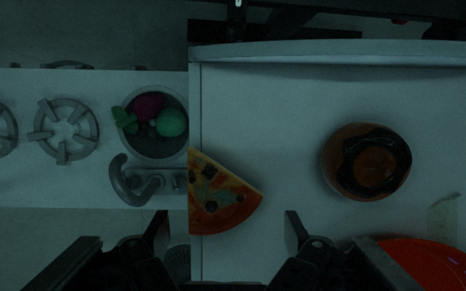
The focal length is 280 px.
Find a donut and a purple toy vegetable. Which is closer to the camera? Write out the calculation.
Donut: at (357, 174), depth ≈ 20.3 cm
Purple toy vegetable: at (153, 104), depth ≈ 58.0 cm
Comparison: 20.3 < 58.0
Closer: donut
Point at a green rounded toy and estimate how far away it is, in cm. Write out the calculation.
Location: (169, 123)
Endpoints: (155, 122), (186, 122)
Span in the image = 186 - 155 = 31 px
True span ≈ 6.4 cm
Distance from the camera = focal length · true span / span in the image = 280 · 6.4 / 31 = 57.8 cm
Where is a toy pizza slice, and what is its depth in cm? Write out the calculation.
Location: (221, 205)
Endpoints: (187, 190), (259, 190)
Span in the image = 259 - 187 = 72 px
True span ≈ 5.5 cm
Distance from the camera = focal length · true span / span in the image = 280 · 5.5 / 72 = 21.4 cm
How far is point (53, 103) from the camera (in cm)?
57.3
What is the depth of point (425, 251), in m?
0.24
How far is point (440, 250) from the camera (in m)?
0.23
